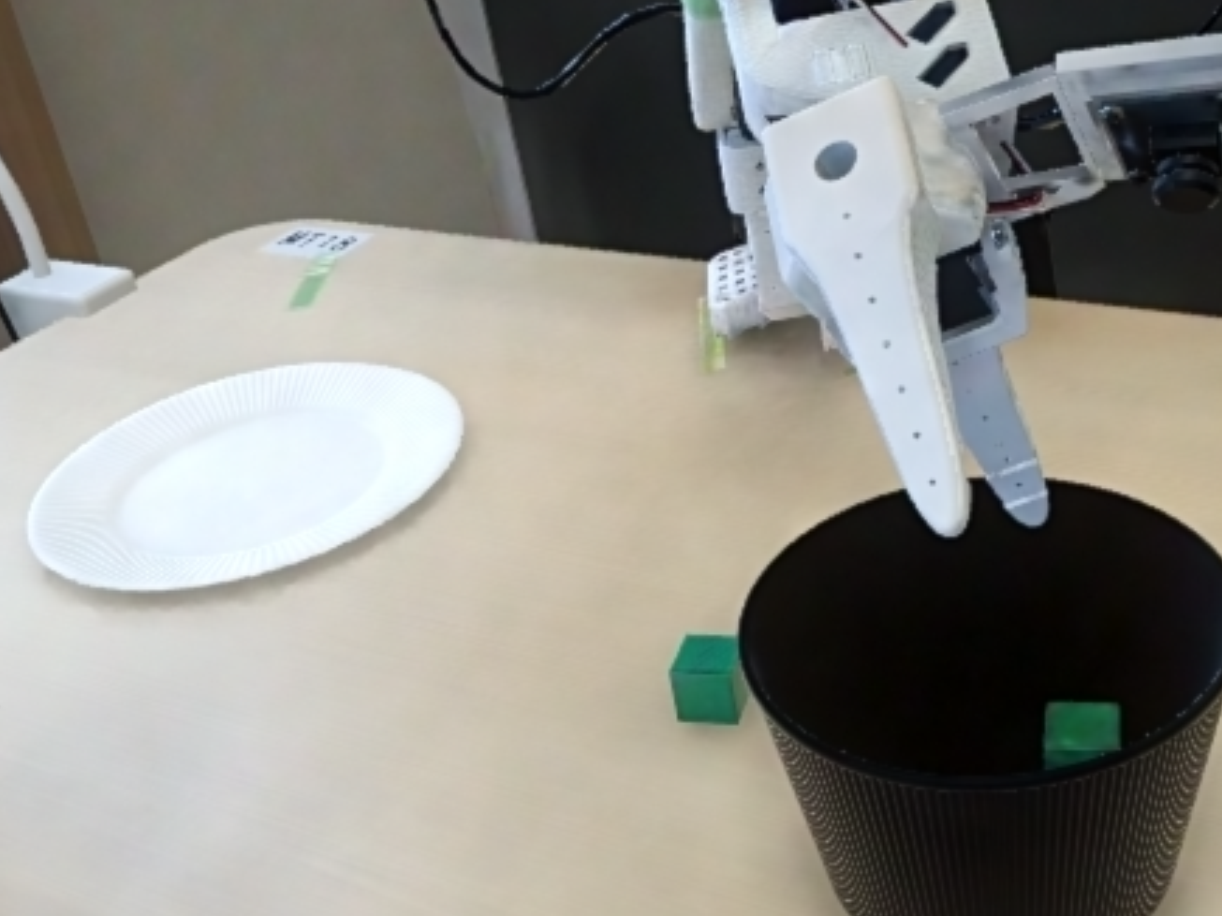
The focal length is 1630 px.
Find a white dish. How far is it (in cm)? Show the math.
Pixel: (296, 493)
Opposite edges: (28, 537), (460, 414)
Size in pixels = √((460 - 28)² + (537 - 414)²) = 449 px
Physical size ≈ 17.9 cm
Depth = focal length × physical size / size in pixels = 1630 × 17.9 / 449 = 65.0 cm
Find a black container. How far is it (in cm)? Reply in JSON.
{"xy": [880, 748], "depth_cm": 48.5}
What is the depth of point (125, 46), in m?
1.835
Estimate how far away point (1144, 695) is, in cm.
45.9
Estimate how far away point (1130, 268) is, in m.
1.153
